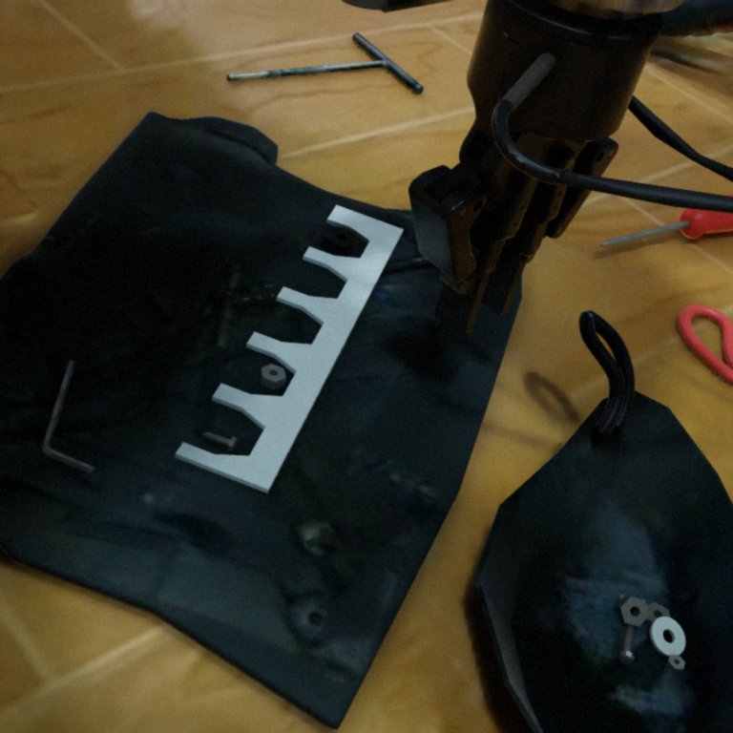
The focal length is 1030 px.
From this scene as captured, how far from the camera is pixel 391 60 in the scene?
92.9cm

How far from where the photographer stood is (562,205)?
54.9cm

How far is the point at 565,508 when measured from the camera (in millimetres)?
547

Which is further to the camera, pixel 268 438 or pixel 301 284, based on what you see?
pixel 301 284

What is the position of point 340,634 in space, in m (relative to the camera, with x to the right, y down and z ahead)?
(-0.012, 0.119, 0.458)

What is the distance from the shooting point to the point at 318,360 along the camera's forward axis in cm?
58.7

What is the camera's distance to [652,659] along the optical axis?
497mm

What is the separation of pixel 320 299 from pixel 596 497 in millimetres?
202

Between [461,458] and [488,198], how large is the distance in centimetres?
15.1

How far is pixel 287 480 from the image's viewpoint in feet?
1.703

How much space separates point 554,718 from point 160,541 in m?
0.194

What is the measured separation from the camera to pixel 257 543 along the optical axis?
0.485m

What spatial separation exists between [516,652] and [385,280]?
273 mm

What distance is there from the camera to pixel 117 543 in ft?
1.531

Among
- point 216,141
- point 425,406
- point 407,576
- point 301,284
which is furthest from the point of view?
point 216,141

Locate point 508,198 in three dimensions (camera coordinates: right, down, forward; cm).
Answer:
(6.8, -8.0, 49.5)

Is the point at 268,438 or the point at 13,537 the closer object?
the point at 13,537
